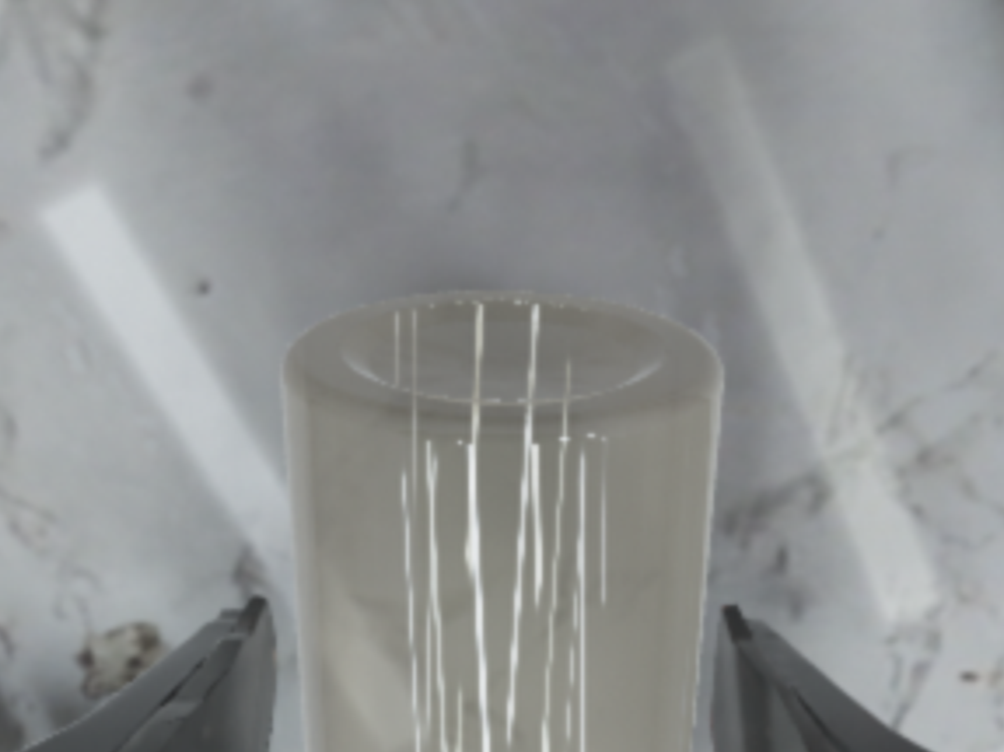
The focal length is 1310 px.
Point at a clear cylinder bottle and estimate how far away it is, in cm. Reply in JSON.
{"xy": [463, 645], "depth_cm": 11.5}
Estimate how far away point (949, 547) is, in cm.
15.9
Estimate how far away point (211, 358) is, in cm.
14.8
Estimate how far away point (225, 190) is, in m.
0.14
